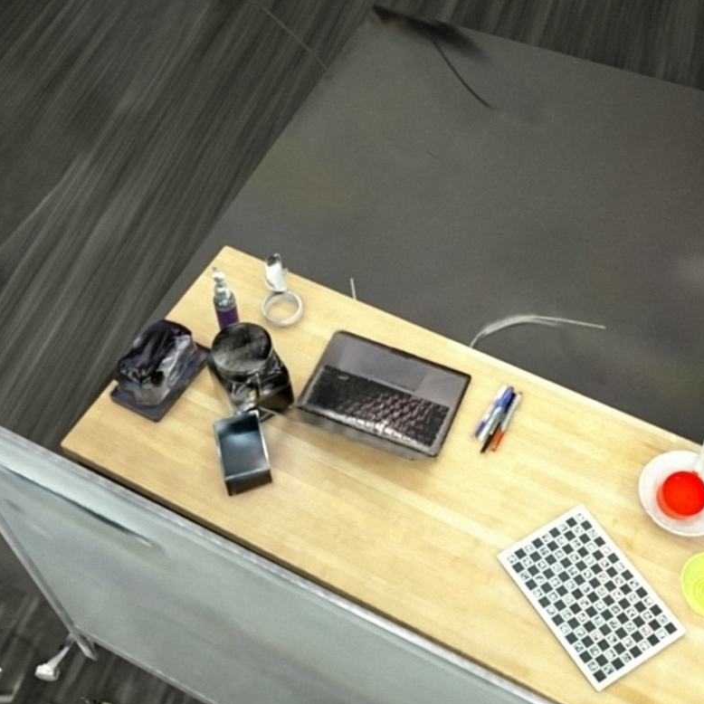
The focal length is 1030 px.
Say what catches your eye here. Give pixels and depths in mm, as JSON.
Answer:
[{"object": "black tray", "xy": [230, 432], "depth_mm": 2074}, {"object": "red measuring cup", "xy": [684, 505], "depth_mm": 1930}, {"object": "laptop", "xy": [421, 407], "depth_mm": 2089}]

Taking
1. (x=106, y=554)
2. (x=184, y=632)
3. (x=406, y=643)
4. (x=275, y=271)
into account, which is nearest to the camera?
(x=406, y=643)

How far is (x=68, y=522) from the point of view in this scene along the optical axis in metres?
1.85

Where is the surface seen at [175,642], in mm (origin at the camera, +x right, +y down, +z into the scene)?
(-365, 601, 2133)

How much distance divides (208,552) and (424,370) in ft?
2.39

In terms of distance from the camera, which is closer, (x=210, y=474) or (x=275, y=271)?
(x=210, y=474)

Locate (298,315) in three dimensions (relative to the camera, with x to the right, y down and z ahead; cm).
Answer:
(-11.6, -7.8, 223.4)

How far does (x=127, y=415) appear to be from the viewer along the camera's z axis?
2135mm

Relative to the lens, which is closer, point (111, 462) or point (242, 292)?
point (111, 462)

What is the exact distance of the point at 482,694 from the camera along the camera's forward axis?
145.1cm

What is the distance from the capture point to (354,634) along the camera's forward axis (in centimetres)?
153.3

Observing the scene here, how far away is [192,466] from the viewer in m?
2.06

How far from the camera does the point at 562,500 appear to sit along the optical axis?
6.457 feet

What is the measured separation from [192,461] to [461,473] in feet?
1.75

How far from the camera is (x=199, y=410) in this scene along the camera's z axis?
2.13 m

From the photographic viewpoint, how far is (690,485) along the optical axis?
194.3 cm

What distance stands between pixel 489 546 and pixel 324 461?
366 millimetres

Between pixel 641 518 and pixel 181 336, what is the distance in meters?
0.98
